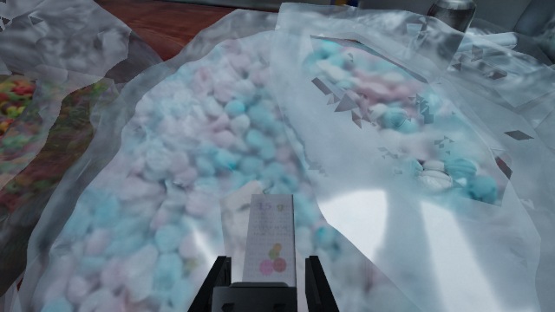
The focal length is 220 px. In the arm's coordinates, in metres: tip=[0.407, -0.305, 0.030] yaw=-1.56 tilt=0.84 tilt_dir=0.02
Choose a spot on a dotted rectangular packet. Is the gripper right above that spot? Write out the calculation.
Dotted rectangular packet: pixel (278, 230)
Where the gripper would land: (268, 281)
Offset right in the picture ≈ 0.008 m
Offset up in the picture ≈ 0.044 m
Picture right, in the arm's axes = (cos(yaw), sin(yaw)) = (cos(-1.56), sin(-1.56)) = (0.011, -1.000)
Picture up, in the arm's axes = (-sin(yaw), cos(yaw)) = (1.000, 0.011)
Move = offset right × picture right + offset up × picture up = 0.008 × (0.011, -1.000) + 0.044 × (1.000, 0.011) = (0.044, -0.008) m
New position = tip + move = (0.407, -0.305) + (0.044, -0.008) = (0.451, -0.313) m
Distance to move = √(0.044² + (-0.008)²) = 0.045 m
Lined up (within 0.02 m)? 0.045 ≥ 0.02, so no
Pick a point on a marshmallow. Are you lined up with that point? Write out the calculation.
Marshmallow: pixel (447, 179)
Where the gripper would land: (268, 281)
Offset right in the picture ≈ 0.168 m
Offset up in the picture ≈ 0.078 m
Picture right, in the arm's axes = (cos(yaw), sin(yaw)) = (cos(-1.56), sin(-1.56)) = (0.011, -1.000)
Picture up, in the arm's axes = (-sin(yaw), cos(yaw)) = (1.000, 0.011)
Move = offset right × picture right + offset up × picture up = 0.168 × (0.011, -1.000) + 0.078 × (1.000, 0.011) = (0.080, -0.167) m
New position = tip + move = (0.407, -0.305) + (0.080, -0.167) = (0.487, -0.472) m
Distance to move = √(0.080² + (-0.167)²) = 0.185 m
Lined up (within 0.02 m)? 0.185 ≥ 0.02, so no
